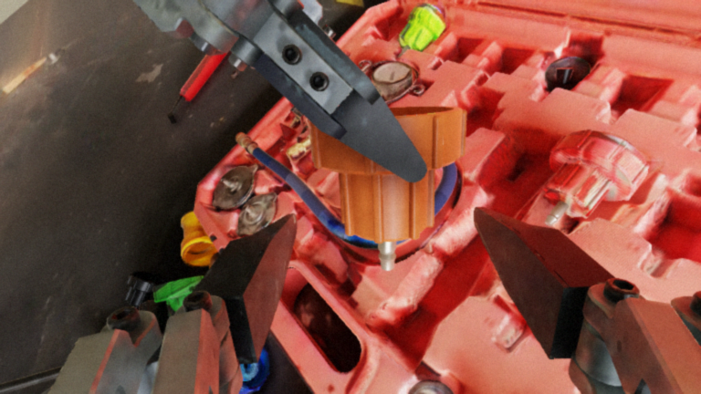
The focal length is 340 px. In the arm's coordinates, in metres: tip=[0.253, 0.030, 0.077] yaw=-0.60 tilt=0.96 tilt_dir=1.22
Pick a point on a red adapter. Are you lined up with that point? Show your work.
Red adapter: at (575, 193)
Spot straight below the gripper: (389, 221)
Offset right in the image ≈ 0.107 m
Offset up in the image ≈ 0.070 m
Image right, in the arm's axes = (cos(yaw), sin(yaw)) = (cos(-0.60), sin(-0.60)) = (0.825, -0.565)
Image up, in the arm's axes = (-sin(yaw), cos(yaw)) = (0.565, 0.825)
Move = offset right * image right + offset up * image up = 0.107 * (0.825, -0.565) + 0.070 * (0.565, 0.825) = (0.128, -0.003) m
Goal = tip + move = (0.253, 0.030) + (0.128, -0.003) = (0.381, 0.027) m
Length of the move = sqrt(0.128^2 + (-0.003)^2) = 0.128 m
Lined up (within 0.02 m)? 0.128 >= 0.02, so no
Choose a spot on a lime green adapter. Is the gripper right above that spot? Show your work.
Lime green adapter: at (431, 27)
Spot straight below the gripper: (389, 221)
Offset right in the image ≈ 0.031 m
Offset up in the image ≈ 0.365 m
Image right, in the arm's axes = (cos(yaw), sin(yaw)) = (cos(-0.60), sin(-0.60)) = (0.825, -0.565)
Image up, in the arm's axes = (-sin(yaw), cos(yaw)) = (0.565, 0.825)
Move = offset right * image right + offset up * image up = 0.031 * (0.825, -0.565) + 0.365 * (0.565, 0.825) = (0.232, 0.284) m
Goal = tip + move = (0.253, 0.030) + (0.232, 0.284) = (0.485, 0.314) m
Length of the move = sqrt(0.232^2 + 0.284^2) = 0.367 m
Lined up (within 0.02 m)? 0.367 >= 0.02, so no
